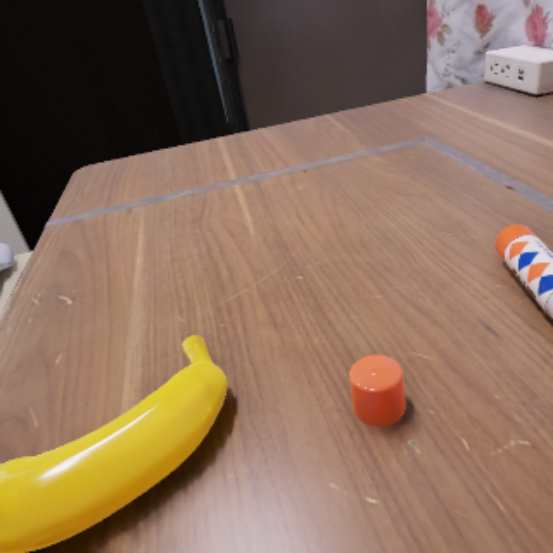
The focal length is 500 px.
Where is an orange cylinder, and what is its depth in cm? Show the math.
Pixel: (377, 398)
Opposite edges: (375, 356), (380, 426)
Size in the image = √((380 - 375)² + (426 - 356)²) = 70 px
Real size ≈ 3.5 cm
Depth = focal length · real size / size in the image = 500 · 3.5 / 70 = 25.0 cm
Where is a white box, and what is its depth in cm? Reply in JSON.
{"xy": [502, 68], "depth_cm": 75.9}
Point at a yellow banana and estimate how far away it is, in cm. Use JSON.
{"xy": [88, 465], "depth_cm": 21.5}
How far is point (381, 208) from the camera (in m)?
0.470
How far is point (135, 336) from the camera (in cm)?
35.0
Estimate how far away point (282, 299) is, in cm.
36.2
